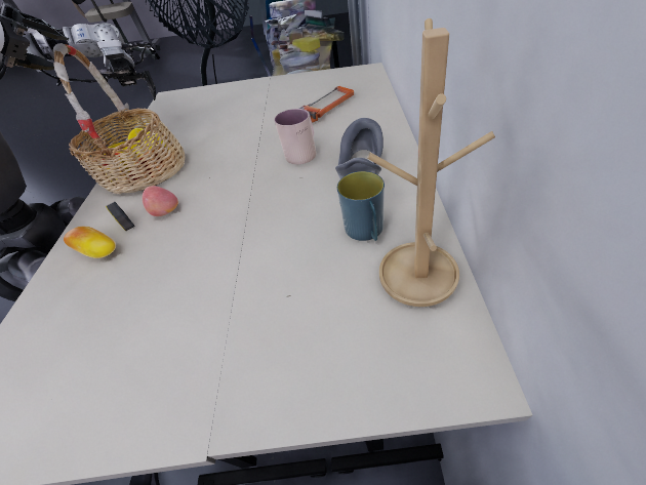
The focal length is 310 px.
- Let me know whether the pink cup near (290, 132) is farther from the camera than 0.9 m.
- no
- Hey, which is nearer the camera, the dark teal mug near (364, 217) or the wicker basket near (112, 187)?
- The dark teal mug is nearer.
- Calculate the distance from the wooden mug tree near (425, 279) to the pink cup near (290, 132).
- Estimated: 0.448 m.
